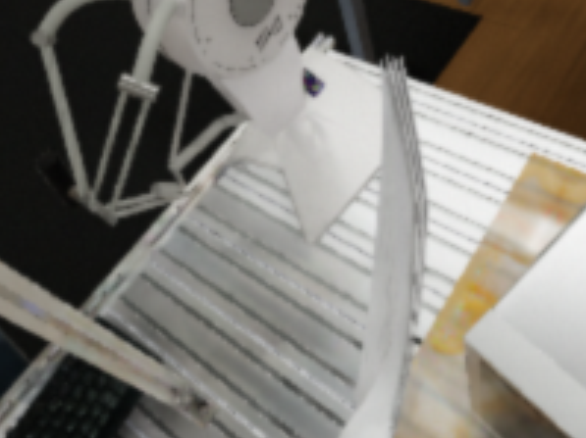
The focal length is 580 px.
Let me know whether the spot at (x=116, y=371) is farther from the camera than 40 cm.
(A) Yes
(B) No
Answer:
(A)
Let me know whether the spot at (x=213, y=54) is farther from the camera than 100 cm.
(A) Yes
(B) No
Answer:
(B)
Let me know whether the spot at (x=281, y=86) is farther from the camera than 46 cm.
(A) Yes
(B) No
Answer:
(A)
